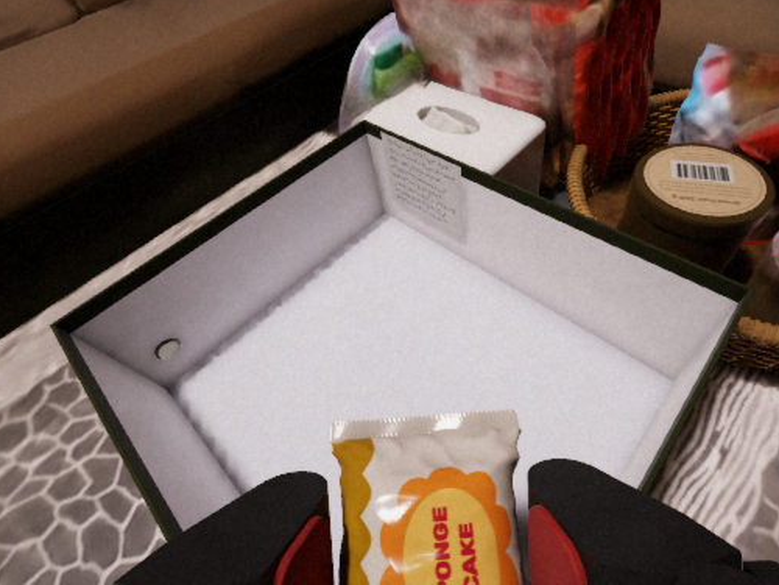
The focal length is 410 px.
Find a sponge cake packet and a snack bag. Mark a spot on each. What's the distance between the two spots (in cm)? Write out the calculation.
Sponge cake packet: at (413, 518), depth ≈ 12.9 cm
Snack bag: at (452, 35), depth ≈ 40.1 cm
Gap across the image ≈ 31.0 cm
Depth gap = 40.1 − 12.9 = 27.2 cm
Straight-line distance = √(gap across the image² + depth gap²) = √(31.0² + 27.2²) = 41.2 cm
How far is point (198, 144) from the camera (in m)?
0.975
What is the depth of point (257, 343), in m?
0.384
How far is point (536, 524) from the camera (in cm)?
12.2
